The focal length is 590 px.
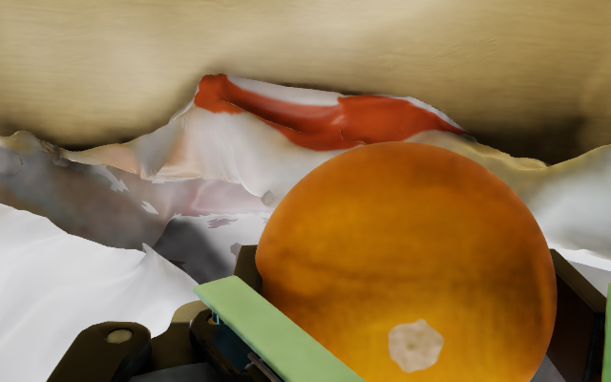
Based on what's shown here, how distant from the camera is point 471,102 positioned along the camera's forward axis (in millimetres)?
301

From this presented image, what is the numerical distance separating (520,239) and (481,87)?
0.597ft

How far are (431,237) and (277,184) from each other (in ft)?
0.484

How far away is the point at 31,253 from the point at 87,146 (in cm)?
8.6

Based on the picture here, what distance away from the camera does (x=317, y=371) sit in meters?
0.088

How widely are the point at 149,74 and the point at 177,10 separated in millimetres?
40

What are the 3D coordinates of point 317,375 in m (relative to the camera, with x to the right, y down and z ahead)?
(0.002, 0.027, 0.087)

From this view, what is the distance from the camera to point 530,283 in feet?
0.415

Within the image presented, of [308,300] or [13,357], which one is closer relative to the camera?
[308,300]

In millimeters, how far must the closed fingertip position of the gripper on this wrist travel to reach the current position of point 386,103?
141

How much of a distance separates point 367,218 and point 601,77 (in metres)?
0.221

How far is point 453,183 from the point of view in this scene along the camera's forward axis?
0.423ft

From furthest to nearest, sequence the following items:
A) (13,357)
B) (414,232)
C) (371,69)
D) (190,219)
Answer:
1. (190,219)
2. (13,357)
3. (371,69)
4. (414,232)

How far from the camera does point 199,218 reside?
1.125ft

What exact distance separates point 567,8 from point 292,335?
22.8cm

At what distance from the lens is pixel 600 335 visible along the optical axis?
0.415ft

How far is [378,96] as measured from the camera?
293 mm

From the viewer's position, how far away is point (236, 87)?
284 millimetres

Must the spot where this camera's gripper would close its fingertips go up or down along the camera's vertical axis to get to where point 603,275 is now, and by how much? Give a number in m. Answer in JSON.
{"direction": "down", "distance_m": 0.023}

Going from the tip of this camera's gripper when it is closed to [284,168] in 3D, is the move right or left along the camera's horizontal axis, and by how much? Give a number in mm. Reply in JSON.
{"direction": "left", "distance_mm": 34}

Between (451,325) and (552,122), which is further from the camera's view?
(552,122)

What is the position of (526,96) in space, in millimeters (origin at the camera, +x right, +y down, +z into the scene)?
(112, -48, 299)

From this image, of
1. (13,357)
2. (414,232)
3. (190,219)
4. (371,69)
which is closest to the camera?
(414,232)

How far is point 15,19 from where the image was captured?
261mm

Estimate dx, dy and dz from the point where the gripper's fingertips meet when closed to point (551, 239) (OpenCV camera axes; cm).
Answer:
(7.3, -0.3, 6.3)

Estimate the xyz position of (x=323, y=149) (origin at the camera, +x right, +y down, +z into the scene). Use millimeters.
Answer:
(8, -19, 273)
